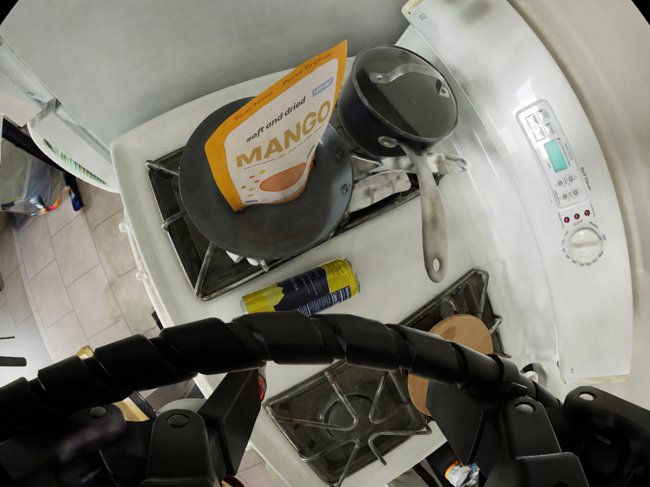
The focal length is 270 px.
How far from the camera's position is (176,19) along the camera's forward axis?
0.212 meters

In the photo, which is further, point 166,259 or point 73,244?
point 73,244

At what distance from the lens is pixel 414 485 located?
1128 millimetres

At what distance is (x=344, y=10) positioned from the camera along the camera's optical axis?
12.82 inches

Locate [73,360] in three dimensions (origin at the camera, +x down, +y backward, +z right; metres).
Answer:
(0.022, -0.031, -0.047)

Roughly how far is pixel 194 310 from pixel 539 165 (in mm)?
526

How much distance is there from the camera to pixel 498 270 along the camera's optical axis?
0.458m

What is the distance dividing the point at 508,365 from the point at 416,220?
0.392m

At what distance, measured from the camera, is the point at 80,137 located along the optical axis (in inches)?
11.04

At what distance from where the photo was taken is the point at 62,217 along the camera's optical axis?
98.6 cm

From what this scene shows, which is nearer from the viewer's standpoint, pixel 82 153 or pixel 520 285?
pixel 82 153

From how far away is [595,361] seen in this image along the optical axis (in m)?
0.270

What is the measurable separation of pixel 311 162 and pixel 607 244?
442 mm

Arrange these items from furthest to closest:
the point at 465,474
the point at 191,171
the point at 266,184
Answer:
the point at 465,474, the point at 191,171, the point at 266,184

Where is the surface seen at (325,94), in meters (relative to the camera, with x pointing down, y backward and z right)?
(-0.125, -0.203, 0.000)

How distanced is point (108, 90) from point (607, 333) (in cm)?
84.4

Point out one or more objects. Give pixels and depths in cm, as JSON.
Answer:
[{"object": "oven knob", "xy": [583, 250], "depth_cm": 24.8}, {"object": "grate", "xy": [487, 277], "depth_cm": 41.4}, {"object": "glass pot lid", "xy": [425, 96], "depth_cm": 30.2}]

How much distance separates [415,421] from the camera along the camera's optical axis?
397 mm
